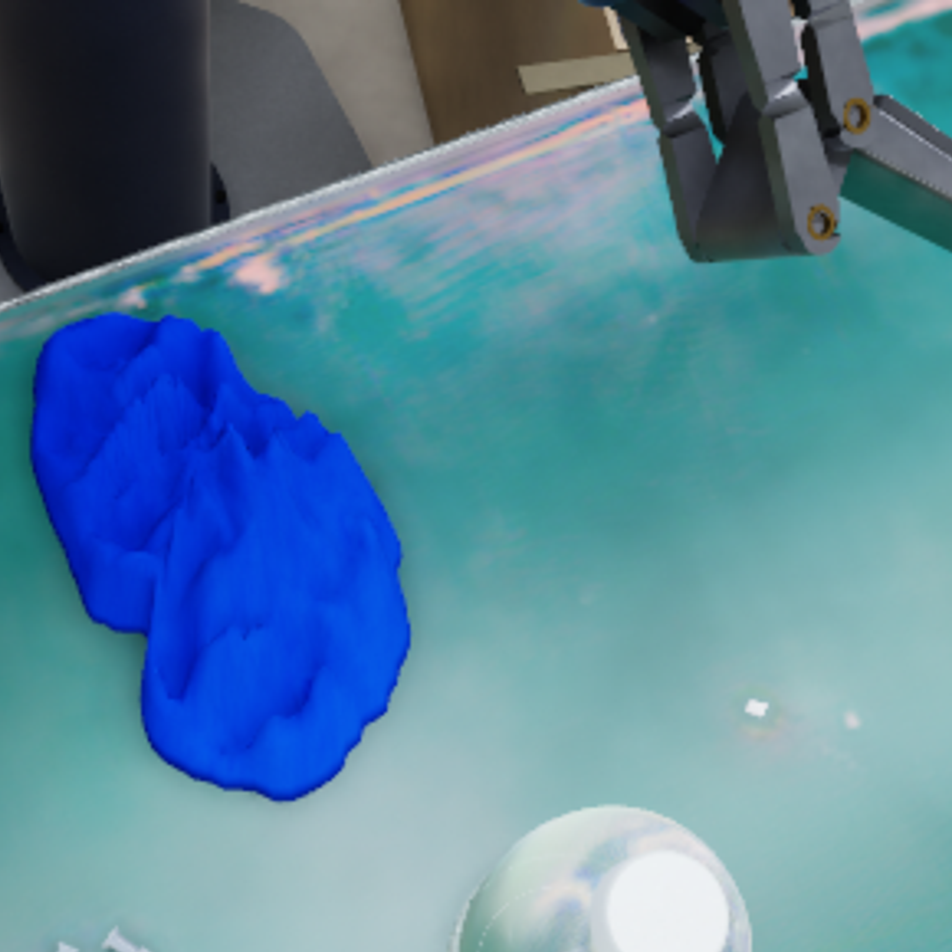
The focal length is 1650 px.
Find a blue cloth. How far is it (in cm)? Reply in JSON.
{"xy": [251, 612], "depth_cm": 61.6}
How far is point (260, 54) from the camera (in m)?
1.58
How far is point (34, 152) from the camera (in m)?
1.25
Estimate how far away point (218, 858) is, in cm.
60.5
